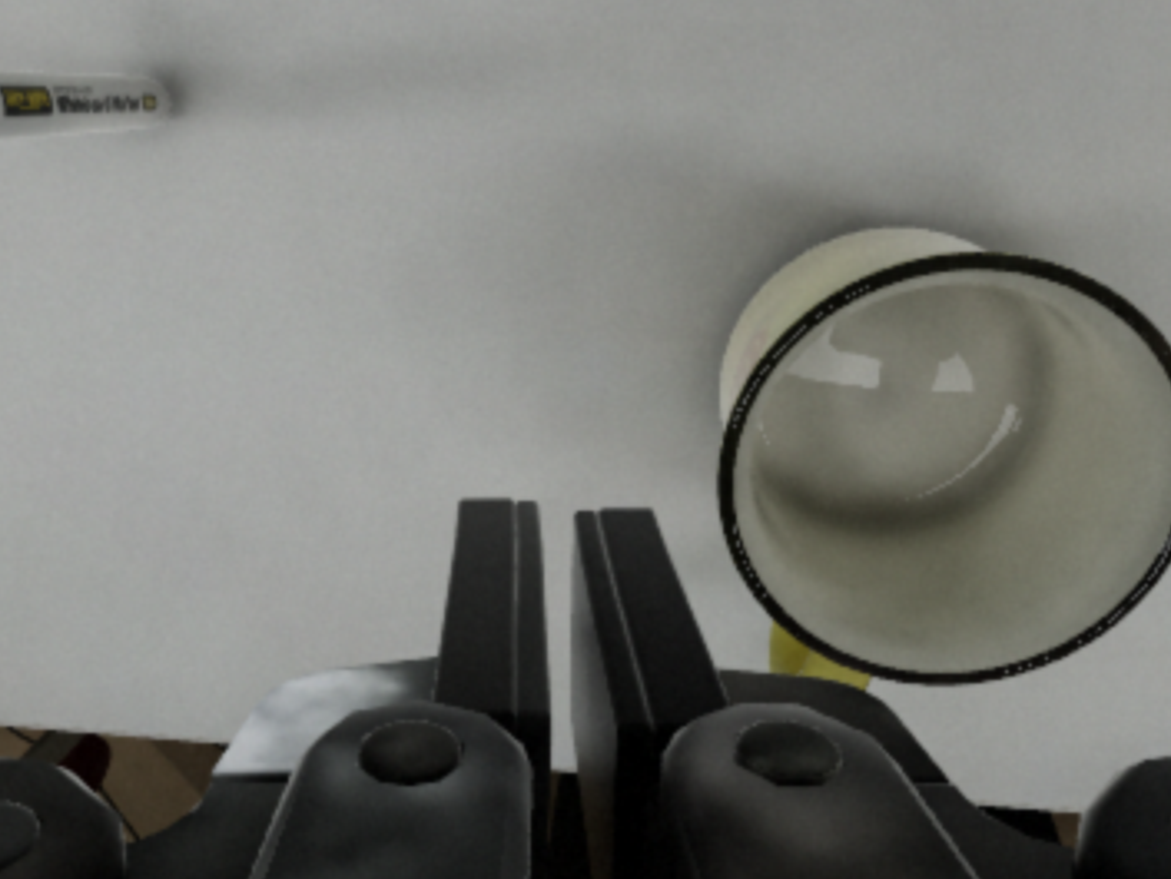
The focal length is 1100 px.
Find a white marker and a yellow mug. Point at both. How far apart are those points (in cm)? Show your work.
White marker: at (104, 111), depth: about 27.9 cm
Yellow mug: at (1023, 403), depth: about 29.9 cm
Difference in the image plane: about 25.4 cm
Depth difference = 29.9 - 27.9 = 2.0 cm
Straight-line distance = sqrt(difference in the image plane^2 + depth difference^2) = sqrt(25.4^2 + 2.0^2) = 25.5 cm
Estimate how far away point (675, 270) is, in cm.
31.3
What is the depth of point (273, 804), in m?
0.060
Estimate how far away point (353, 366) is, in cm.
33.5
